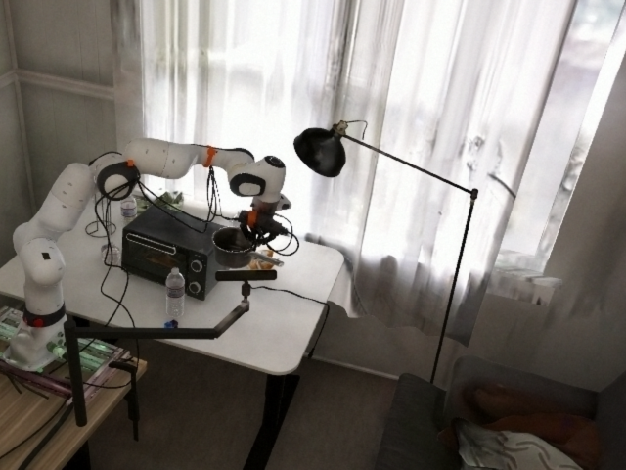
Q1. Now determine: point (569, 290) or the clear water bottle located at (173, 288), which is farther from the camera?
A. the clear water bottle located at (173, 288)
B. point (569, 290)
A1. B

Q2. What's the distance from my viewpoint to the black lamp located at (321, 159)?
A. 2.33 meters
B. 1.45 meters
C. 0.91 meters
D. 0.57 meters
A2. A

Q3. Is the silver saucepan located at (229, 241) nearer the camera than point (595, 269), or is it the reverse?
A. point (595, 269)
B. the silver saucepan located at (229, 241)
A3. B

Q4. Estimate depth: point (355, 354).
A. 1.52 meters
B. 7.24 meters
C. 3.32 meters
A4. C

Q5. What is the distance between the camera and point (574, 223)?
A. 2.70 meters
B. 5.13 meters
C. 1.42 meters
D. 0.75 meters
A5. A

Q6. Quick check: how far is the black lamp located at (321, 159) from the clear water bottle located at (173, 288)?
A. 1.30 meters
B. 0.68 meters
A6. B

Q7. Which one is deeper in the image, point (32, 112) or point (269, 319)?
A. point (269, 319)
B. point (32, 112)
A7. B

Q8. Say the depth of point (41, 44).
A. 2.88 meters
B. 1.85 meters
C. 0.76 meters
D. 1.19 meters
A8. A

